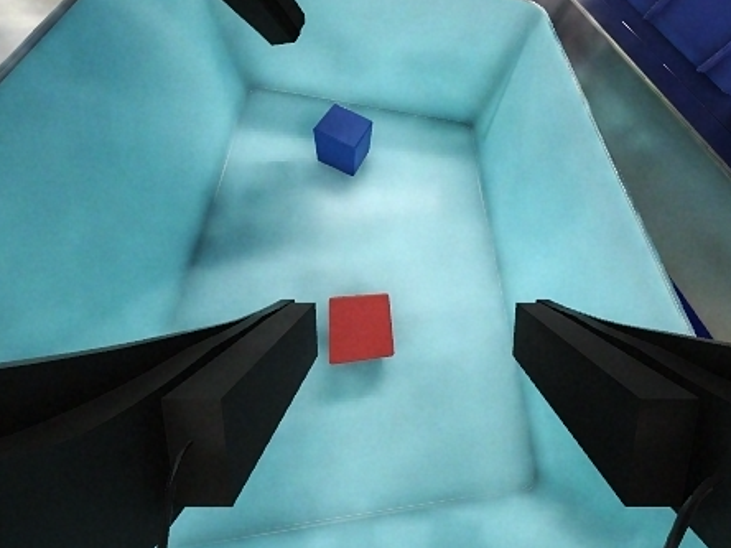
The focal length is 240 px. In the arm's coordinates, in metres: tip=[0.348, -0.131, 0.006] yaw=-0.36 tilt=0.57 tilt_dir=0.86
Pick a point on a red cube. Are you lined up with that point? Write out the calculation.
Red cube: pixel (354, 320)
Where the gripper would land: (390, 327)
Error right in the picture ≈ -0.022 m
Error up in the picture ≈ 0.004 m
Picture right, in the arm's axes = (cos(yaw), sin(yaw)) = (cos(-0.36), sin(-0.36)) = (0.936, -0.352)
Picture up, in the arm's axes = (-sin(yaw), cos(yaw)) = (0.352, 0.936)
Move = error right × picture right + error up × picture up = -0.022 × (0.936, -0.352) + 0.004 × (0.352, 0.936) = (-0.019, 0.011) m
Goal = tip + move = (0.348, -0.131) + (-0.019, 0.011) = (0.329, -0.120) m
Length of the move = √((-0.019)² + 0.011²) = 0.022 m
Lined up (within 0.02 m)? 0.022 ≥ 0.02, so no
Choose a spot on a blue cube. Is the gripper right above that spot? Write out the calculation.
Blue cube: pixel (351, 132)
Where the gripper would land: (390, 327)
Error right in the picture ≈ -0.034 m
Error up in the picture ≈ 0.138 m
Picture right, in the arm's axes = (cos(yaw), sin(yaw)) = (cos(-0.36), sin(-0.36)) = (0.936, -0.352)
Picture up, in the arm's axes = (-sin(yaw), cos(yaw)) = (0.352, 0.936)
Move = error right × picture right + error up × picture up = -0.034 × (0.936, -0.352) + 0.138 × (0.352, 0.936) = (0.017, 0.141) m
Goal = tip + move = (0.348, -0.131) + (0.017, 0.141) = (0.365, 0.010) m
Length of the move = √(0.017² + 0.141²) = 0.142 m
Lined up (within 0.02 m)? 0.142 ≥ 0.02, so no
